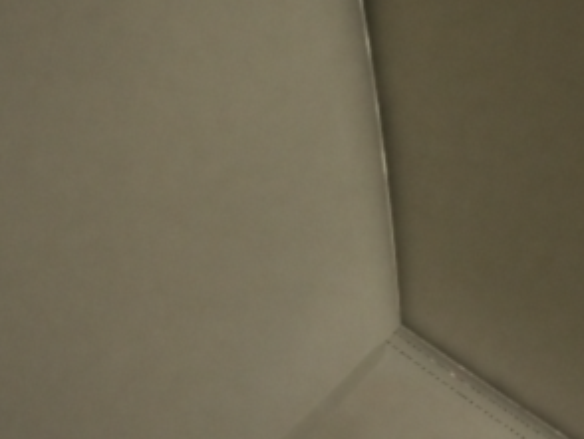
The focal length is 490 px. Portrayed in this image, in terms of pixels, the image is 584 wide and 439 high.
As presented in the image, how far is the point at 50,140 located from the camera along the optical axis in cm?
12.8

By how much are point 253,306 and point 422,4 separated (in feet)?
0.509

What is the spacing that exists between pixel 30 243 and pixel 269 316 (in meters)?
0.136

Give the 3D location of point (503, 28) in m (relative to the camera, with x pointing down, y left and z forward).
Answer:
(-0.064, -0.073, 0.147)

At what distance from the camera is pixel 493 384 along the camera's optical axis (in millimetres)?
328

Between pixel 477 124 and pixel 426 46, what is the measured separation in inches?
1.50

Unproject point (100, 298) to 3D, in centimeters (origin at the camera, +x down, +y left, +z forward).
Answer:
(2.9, 7.0, 16.7)

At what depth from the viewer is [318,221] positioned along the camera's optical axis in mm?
238

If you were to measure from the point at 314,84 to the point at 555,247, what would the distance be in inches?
5.01

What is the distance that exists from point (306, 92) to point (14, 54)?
114mm

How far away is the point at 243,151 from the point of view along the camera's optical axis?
0.183 m

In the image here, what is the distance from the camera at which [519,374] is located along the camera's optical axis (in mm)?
290

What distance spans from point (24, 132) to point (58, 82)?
1.7 cm

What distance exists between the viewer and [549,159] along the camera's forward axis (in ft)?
0.553

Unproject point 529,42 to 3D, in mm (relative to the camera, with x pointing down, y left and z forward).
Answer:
(-58, -80, 143)

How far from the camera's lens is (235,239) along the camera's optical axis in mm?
202

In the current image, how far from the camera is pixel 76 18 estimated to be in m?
0.116

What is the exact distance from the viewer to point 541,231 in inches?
7.74
